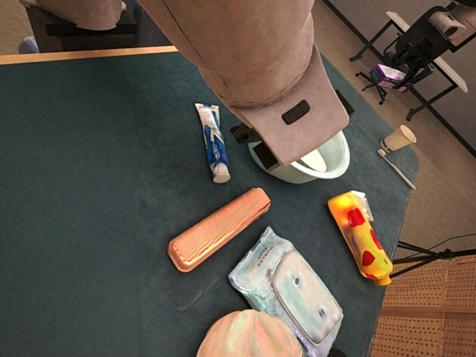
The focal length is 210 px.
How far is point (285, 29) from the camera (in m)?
0.098
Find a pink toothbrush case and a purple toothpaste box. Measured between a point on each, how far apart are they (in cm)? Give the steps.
Pink toothbrush case: pixel (179, 251), depth ≈ 28.2 cm
Purple toothpaste box: pixel (383, 73), depth ≈ 69.2 cm
Offset in the image plane ≈ 71.0 cm
Depth offset = 69.2 - 28.2 = 41.0 cm
Straight-line distance = √(offset in the image plane² + depth offset²) = √(71.0² + 41.0²) = 82.0 cm
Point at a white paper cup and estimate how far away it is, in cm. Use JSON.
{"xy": [396, 137], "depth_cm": 74.9}
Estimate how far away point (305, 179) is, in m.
0.432
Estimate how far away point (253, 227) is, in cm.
38.3
